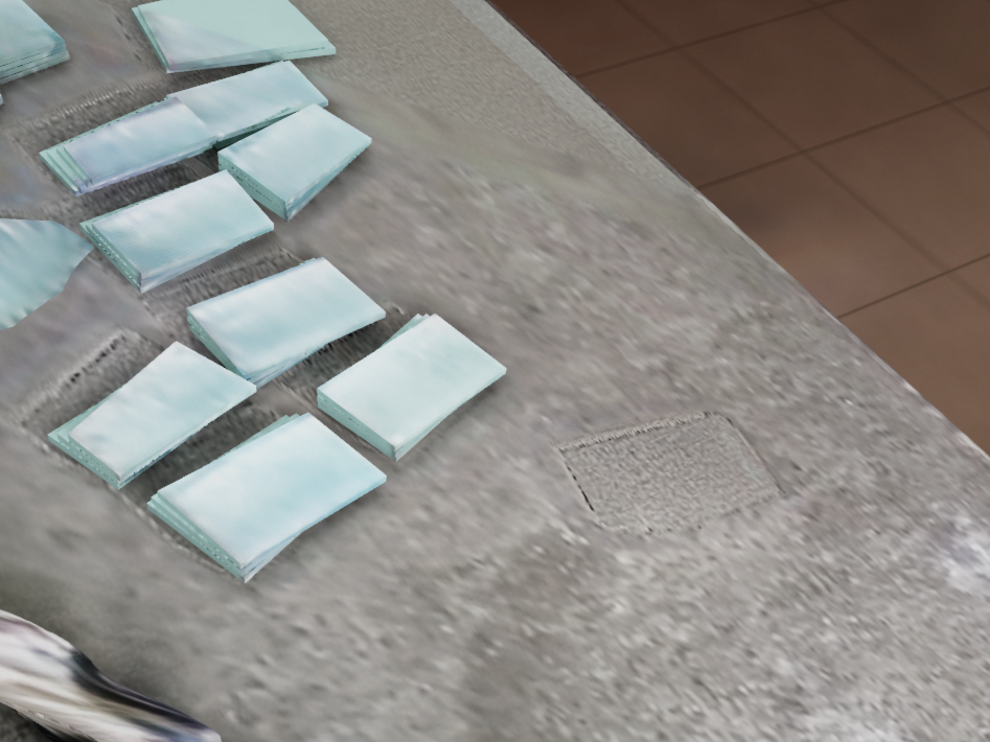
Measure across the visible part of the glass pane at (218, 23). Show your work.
Real size ≈ 8.4 cm
Edge pixels: (150, 34), (298, 11)
Apparent size = √((298 − 150)² + (34 − 11)²) = 150 px
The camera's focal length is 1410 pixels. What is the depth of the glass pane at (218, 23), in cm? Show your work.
Depth = focal length × real size ÷ apparent size = 1410 × 8.4 ÷ 150 = 79.0 cm
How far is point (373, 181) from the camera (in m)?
0.719
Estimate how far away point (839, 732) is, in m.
0.536
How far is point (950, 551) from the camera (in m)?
0.600
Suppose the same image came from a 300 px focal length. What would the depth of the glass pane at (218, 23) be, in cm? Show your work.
Depth = focal length × real size ÷ apparent size = 300 × 8.4 ÷ 150 = 16.8 cm
